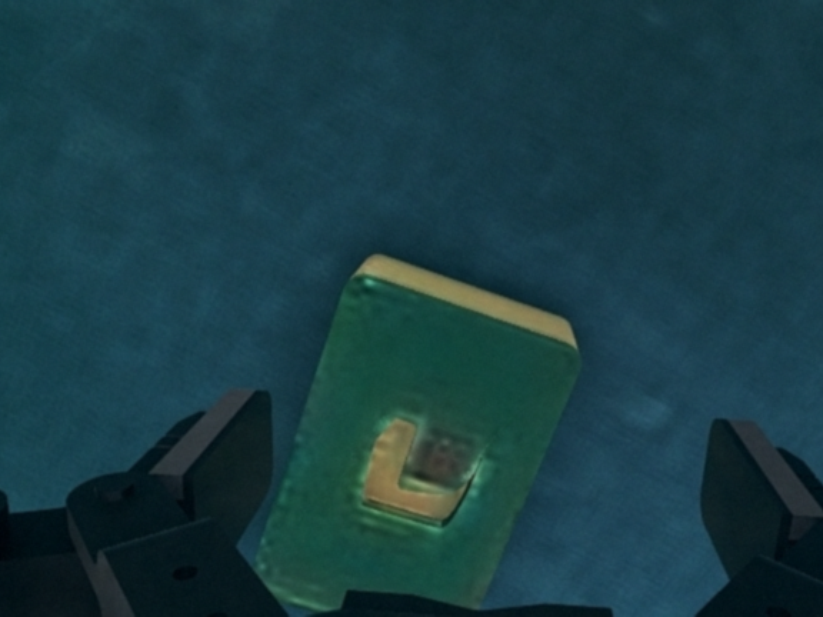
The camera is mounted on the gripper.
Operator: The spot at [349, 159] vs. the spot at [709, 583] — which is nearer the gripper?
Robot: the spot at [349, 159]
Operator: Is the spot at [626, 446] beyond where the jaws end up after a 6.2 cm advance along their pointing direction? Answer yes or no.
Robot: yes
Operator: For alignment with the spot at [626, 446], how should the TCP move across and up or down in its own frame, in cm?
Robot: 4.5 cm right and 4.9 cm down
